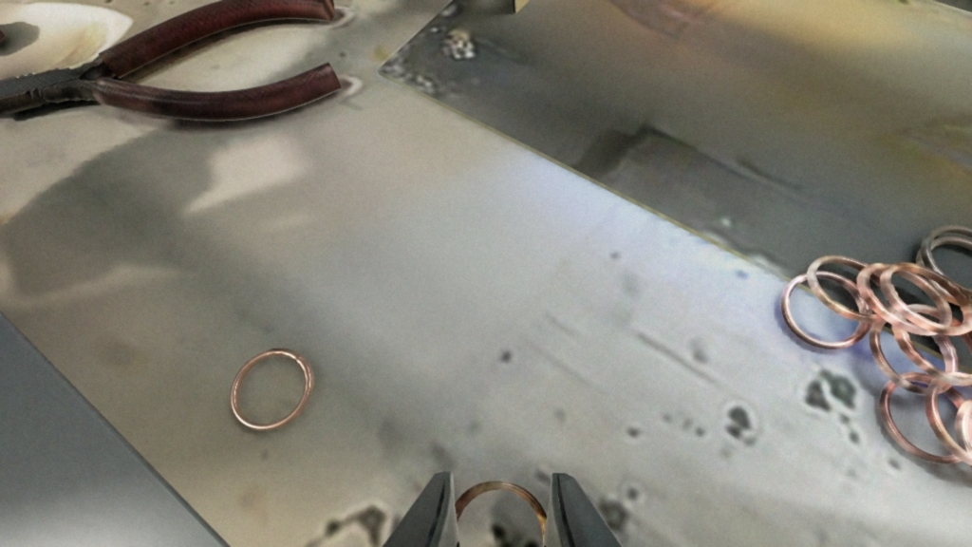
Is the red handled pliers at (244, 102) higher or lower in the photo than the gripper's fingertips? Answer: Higher.
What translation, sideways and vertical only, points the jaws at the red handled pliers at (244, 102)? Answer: 82 mm left and 70 mm up.
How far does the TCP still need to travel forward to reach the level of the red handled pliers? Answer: 92 mm.
